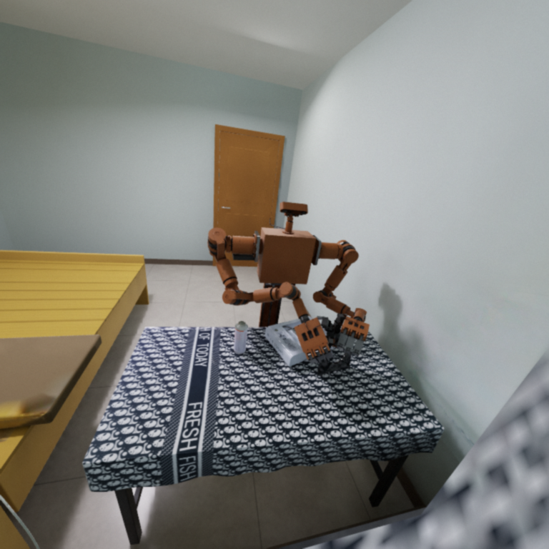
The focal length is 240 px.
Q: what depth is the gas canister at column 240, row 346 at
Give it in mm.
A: 1241 mm.
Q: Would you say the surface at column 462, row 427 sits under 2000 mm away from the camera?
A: Yes.
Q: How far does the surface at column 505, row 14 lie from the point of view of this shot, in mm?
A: 976 mm.
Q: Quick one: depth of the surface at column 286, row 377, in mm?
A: 1159 mm.
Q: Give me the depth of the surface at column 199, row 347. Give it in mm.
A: 1266 mm.
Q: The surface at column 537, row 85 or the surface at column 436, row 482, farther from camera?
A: The surface at column 436, row 482.
